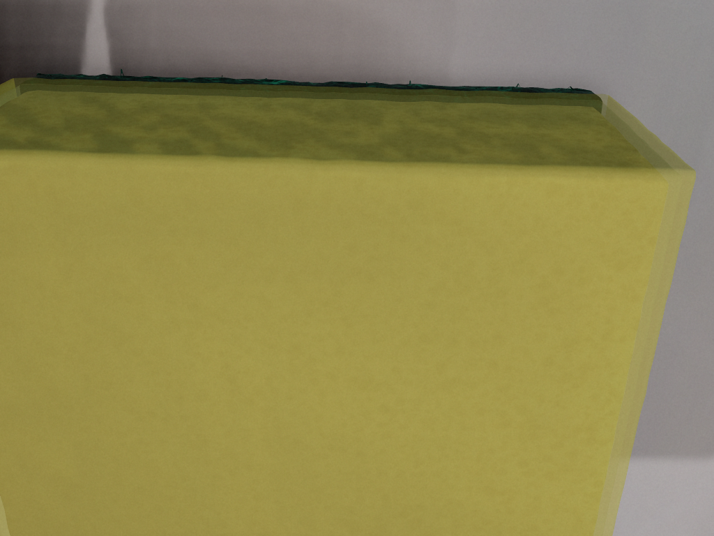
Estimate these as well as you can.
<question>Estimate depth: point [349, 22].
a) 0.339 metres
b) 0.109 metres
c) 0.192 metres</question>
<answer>b) 0.109 metres</answer>
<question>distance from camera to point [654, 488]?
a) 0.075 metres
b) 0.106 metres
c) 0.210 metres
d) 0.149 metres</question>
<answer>d) 0.149 metres</answer>
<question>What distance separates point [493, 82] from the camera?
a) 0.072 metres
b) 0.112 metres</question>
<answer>b) 0.112 metres</answer>
